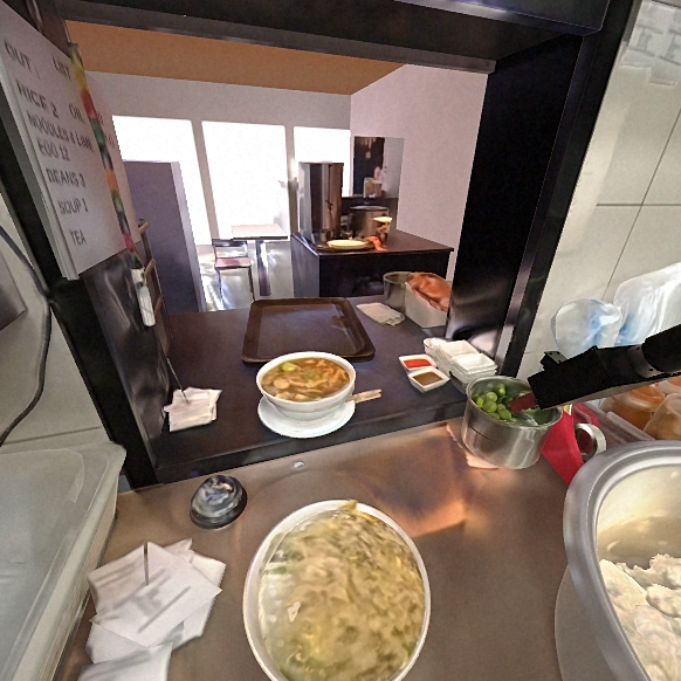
**Question:** need distance the white order slips at [143, 605] to the food at [346, 575]
**Answer:** Roughly 9 in.

**Question:** What's the range from the camera to the food at [346, 575]?
**Answer:** Roughly 14 in.

**Question:** The spot at pixel [309, 665] closer than the white order slips at [143, 605]? True or false?
**Answer:** True.

**Question:** Give the range difference of the spot at pixel [466, 373] relative to the spot at pixel [166, 583].
**Answer:** Roughly 12 in.

